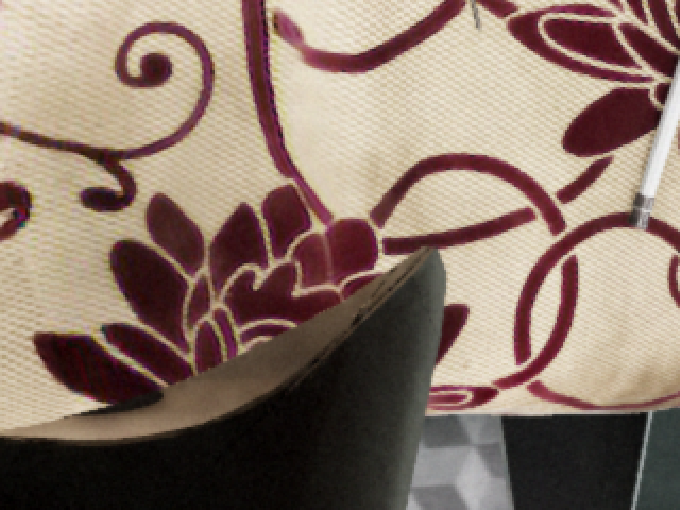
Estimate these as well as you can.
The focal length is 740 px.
Which is closest to the camera between the spot at pixel (317,71) and the spot at pixel (94,264)?
Answer:
the spot at pixel (317,71)
Of the spot at pixel (103,349) and the spot at pixel (553,162), which is a longer way from the camera?
Answer:
the spot at pixel (103,349)
Is the spot at pixel (451,83) less than 10 cm from the camera? Yes or no?
Answer:
no
Estimate depth: the spot at pixel (562,385).
Answer:
approximately 33.9 cm
What is the direct line distance between the spot at pixel (103,349) and the spot at pixel (317,71)?
Answer:
approximately 14.3 cm
Along the viewing direction, how far away is the spot at pixel (41,226)?
Answer:
approximately 33.9 cm
